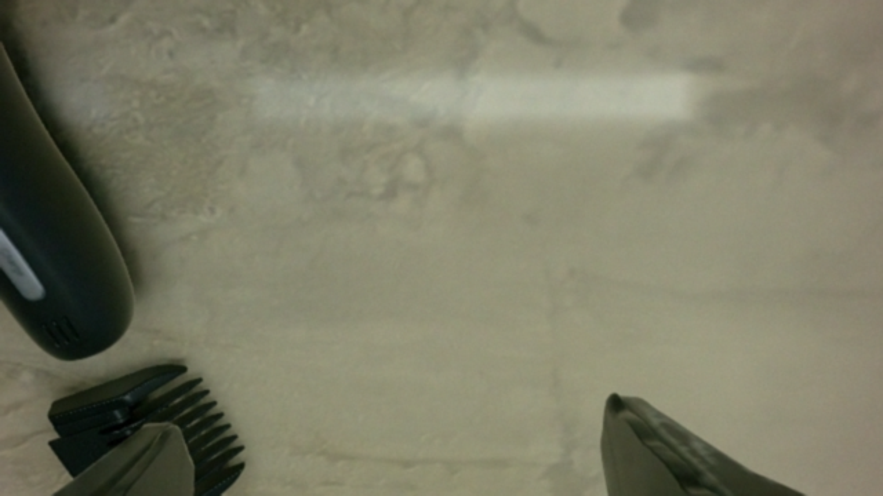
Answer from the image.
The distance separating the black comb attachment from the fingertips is 7.2 in.
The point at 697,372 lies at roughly 12.2 in from the camera.
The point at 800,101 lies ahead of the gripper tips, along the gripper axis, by 5.1 in.
